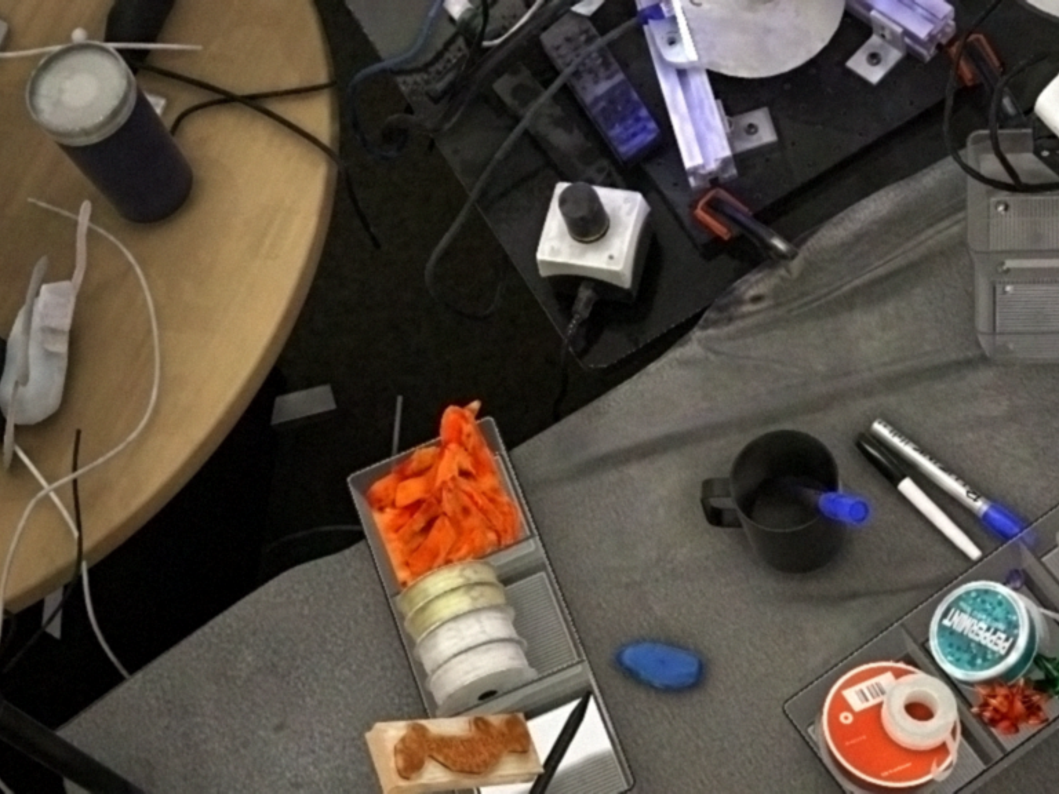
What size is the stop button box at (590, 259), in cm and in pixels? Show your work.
Real size ≈ 10.8 cm
Edges: (576, 314), (609, 187)
Size in the image = √((609 - 576)² + (314 - 187)²) = 131 px
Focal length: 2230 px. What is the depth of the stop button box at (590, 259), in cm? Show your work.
Distance = focal length × real size / size in the image = 2230 × 10.8 / 131 = 183.8 cm
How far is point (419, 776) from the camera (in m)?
1.616
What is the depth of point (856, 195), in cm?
186.7
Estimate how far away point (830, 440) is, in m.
1.780
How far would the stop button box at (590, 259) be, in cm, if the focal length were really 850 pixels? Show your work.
Distance = focal length × real size / size in the image = 850 × 10.8 / 131 = 70.1 cm
